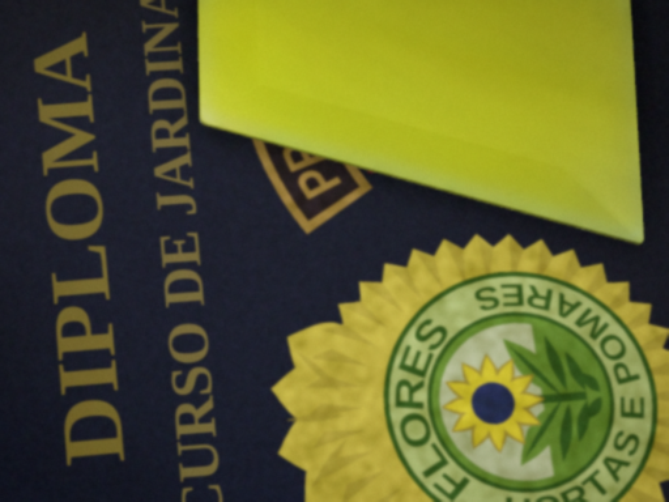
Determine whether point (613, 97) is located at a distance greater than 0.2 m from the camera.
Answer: Yes.
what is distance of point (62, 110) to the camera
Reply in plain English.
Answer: I'd estimate 0.498 m.
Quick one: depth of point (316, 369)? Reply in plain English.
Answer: Point (316, 369) sits about 0.480 m away.
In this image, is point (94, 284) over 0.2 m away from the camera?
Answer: Yes.
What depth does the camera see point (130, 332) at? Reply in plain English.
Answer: It's about 0.480 m away.
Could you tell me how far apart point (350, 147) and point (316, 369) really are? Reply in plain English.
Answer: approx 0.050 m
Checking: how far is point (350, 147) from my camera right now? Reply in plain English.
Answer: Roughly 0.496 m from the viewpoint.
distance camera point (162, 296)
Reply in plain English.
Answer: The camera is 0.484 m from point (162, 296).
